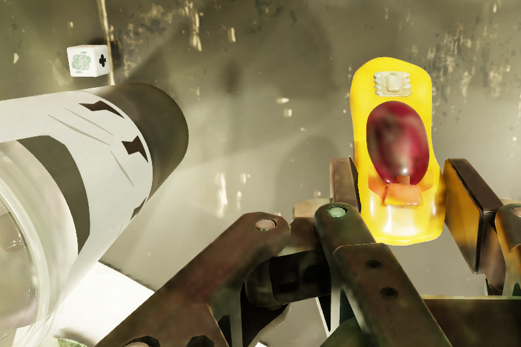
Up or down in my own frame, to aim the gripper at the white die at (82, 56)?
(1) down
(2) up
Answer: (2)
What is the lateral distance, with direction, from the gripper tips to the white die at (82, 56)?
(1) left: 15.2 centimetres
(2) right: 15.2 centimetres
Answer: (1)
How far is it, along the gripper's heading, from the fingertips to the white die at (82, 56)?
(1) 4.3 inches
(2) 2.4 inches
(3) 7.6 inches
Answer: (1)
